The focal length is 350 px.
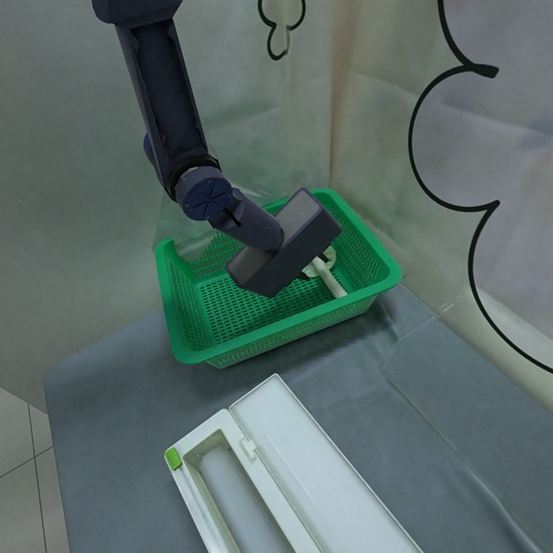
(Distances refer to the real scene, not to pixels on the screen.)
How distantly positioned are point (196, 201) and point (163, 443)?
362 mm

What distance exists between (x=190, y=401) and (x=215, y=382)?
44 millimetres

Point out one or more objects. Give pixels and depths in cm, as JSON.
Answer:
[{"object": "plastic wrap roll", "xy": [218, 521], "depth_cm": 36.4}]

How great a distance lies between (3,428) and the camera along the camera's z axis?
52.34 inches

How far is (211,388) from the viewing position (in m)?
0.541

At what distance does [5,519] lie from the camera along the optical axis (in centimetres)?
112.6

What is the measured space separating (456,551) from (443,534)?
0.017 meters

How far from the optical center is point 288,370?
21.44 inches

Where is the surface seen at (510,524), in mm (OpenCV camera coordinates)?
(260, 276, 391)

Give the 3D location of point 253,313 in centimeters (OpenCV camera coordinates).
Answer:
(-4.1, 6.5, 61.7)

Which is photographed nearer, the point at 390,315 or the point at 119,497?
the point at 119,497

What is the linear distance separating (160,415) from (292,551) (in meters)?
0.252

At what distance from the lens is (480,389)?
0.490m

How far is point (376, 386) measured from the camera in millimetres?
511

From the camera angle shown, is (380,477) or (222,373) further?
(222,373)

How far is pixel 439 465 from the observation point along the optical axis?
0.437 m

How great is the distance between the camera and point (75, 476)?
481mm
